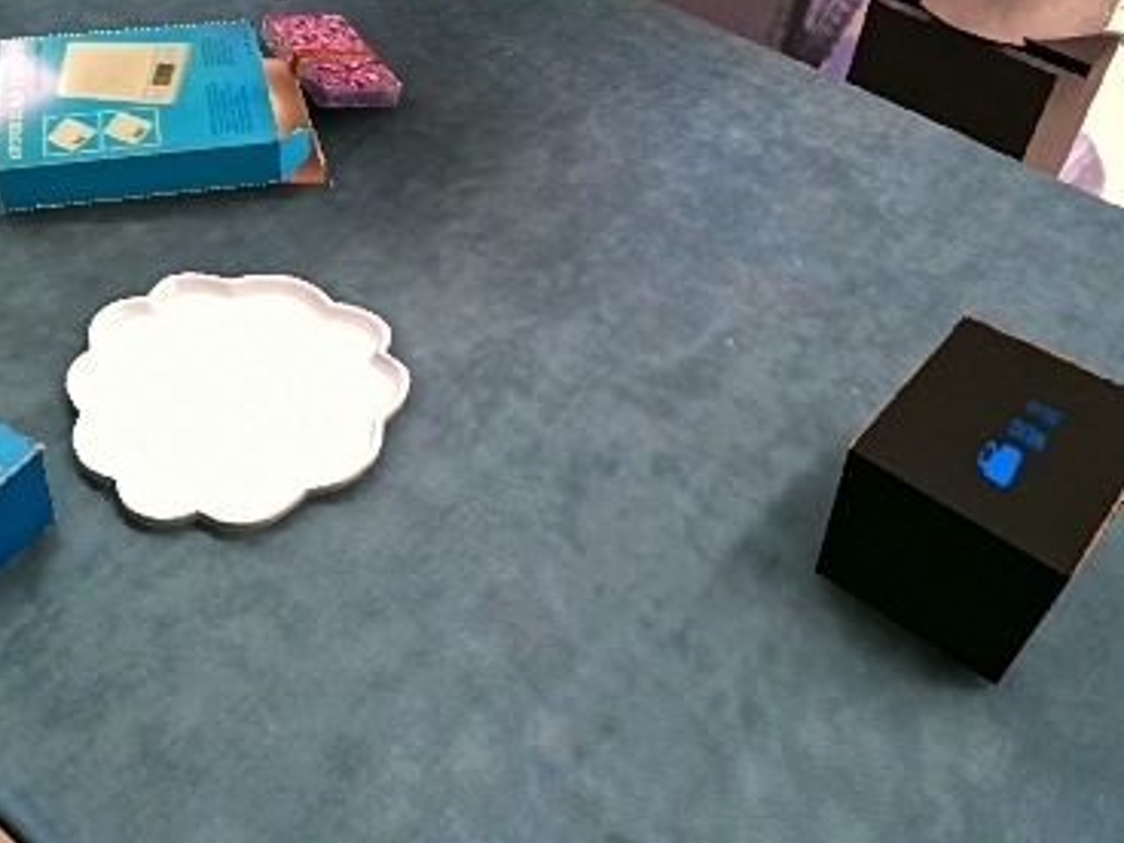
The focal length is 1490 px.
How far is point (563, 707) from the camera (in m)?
0.672
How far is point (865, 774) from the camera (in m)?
0.650
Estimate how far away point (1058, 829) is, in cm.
63.3
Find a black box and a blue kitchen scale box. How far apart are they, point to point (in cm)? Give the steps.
Black box: at (1003, 462), depth ≈ 65.3 cm
Blue kitchen scale box: at (129, 93), depth ≈ 92.4 cm
Difference in the image plane ≈ 48.0 cm
Depth difference = 92.4 − 65.3 = 27.1 cm
Total distance = √(difference in the image plane² + depth difference²) = √(48.0² + 27.1²) = 55.1 cm
